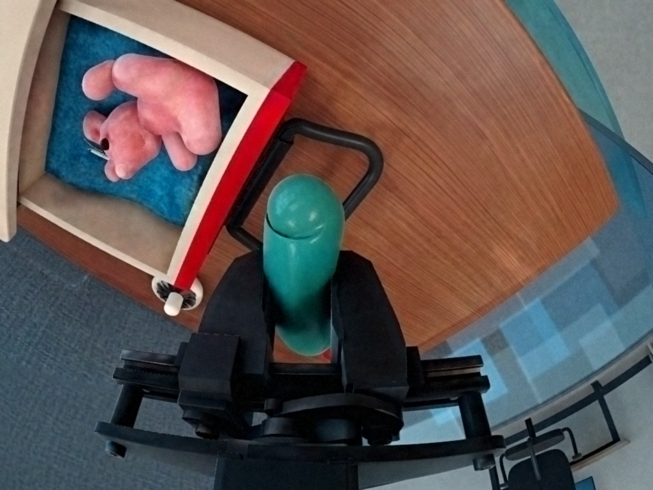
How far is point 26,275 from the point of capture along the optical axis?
0.23 metres

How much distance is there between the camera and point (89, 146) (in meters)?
0.14

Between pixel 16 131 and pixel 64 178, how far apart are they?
59 millimetres

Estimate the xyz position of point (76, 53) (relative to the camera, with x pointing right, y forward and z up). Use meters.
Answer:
(-0.116, 0.102, 0.089)

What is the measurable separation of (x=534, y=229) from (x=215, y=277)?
278 millimetres

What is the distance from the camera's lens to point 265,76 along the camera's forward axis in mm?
109

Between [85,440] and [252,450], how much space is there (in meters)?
0.25

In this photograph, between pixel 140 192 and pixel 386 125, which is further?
pixel 386 125

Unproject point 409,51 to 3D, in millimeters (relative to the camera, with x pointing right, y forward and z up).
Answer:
(48, 162, 111)

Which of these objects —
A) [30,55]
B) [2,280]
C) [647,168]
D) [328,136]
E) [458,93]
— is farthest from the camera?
[647,168]

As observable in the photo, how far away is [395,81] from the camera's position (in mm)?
174

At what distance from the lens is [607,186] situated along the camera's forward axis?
0.21 m

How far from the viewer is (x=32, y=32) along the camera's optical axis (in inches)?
2.52

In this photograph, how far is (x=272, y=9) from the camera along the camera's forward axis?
14.7 centimetres

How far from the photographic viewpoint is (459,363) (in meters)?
0.08

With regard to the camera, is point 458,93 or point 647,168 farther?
point 647,168

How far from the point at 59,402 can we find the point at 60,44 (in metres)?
0.26
